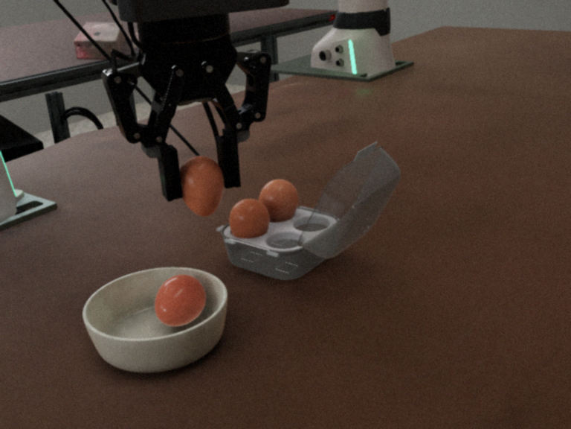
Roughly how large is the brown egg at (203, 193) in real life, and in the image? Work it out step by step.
Actual size ≈ 5.3 cm
Edge pixels: (199, 155), (206, 215)
Size in pixels = √((206 − 199)² + (215 − 155)²) = 60 px
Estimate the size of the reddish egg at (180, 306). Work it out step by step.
Actual size ≈ 4.4 cm
Edge pixels: (180, 275), (180, 326)
Size in pixels = 326 − 275 = 51 px
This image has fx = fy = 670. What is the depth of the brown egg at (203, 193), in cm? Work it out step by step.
Distance = focal length × actual size ÷ size in pixels = 670 × 5.3 ÷ 60 = 59.2 cm
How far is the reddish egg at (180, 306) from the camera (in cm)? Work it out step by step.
Distance = focal length × actual size ÷ size in pixels = 670 × 4.4 ÷ 51 = 57.8 cm
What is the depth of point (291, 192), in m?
0.706
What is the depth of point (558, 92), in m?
1.280
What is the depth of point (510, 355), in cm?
52.9
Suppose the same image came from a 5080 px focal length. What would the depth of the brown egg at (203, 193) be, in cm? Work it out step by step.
Distance = focal length × actual size ÷ size in pixels = 5080 × 5.3 ÷ 60 = 448.7 cm
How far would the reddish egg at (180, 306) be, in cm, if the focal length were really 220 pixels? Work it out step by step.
Distance = focal length × actual size ÷ size in pixels = 220 × 4.4 ÷ 51 = 19.0 cm
